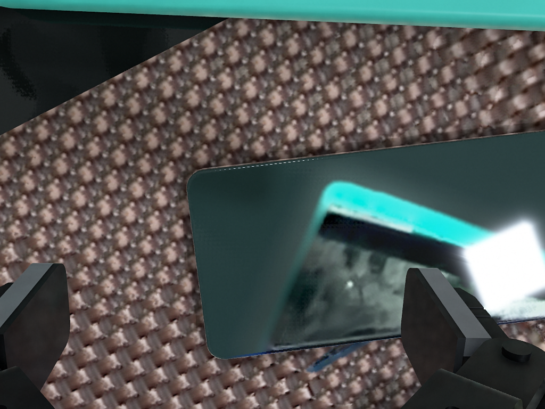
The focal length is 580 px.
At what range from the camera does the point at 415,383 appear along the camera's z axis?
0.800 feet

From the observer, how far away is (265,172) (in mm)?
216

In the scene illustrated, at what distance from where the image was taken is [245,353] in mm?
228

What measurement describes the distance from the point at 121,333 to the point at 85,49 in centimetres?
11.1

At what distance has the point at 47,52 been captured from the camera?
21.6 centimetres

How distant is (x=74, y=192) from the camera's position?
0.224m

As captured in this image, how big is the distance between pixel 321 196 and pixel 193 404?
4.02 inches

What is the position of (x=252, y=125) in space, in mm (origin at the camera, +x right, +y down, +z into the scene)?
(-8, -30, 223)

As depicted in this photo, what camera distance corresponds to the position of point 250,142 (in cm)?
22.4

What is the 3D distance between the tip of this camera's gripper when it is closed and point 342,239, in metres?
0.078

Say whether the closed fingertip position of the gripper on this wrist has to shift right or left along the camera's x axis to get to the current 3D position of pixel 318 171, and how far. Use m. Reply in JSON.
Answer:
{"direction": "right", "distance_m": 0.026}

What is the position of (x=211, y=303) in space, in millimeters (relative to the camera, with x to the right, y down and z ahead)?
(-24, 38, 224)

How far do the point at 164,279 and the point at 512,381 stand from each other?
0.519ft

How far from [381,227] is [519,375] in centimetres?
12.6

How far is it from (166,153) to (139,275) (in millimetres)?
50

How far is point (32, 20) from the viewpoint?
8.41 inches

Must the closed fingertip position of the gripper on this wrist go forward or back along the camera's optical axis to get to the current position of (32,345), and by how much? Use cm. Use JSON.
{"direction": "back", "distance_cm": 3.2}

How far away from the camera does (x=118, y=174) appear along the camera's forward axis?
0.733 feet

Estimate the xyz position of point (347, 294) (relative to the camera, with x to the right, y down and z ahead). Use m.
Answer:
(0.029, 0.035, 0.226)

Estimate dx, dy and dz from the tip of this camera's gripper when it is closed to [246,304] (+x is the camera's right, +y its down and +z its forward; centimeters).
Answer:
(-0.1, 1.6, 7.1)

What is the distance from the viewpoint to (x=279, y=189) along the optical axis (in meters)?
0.218
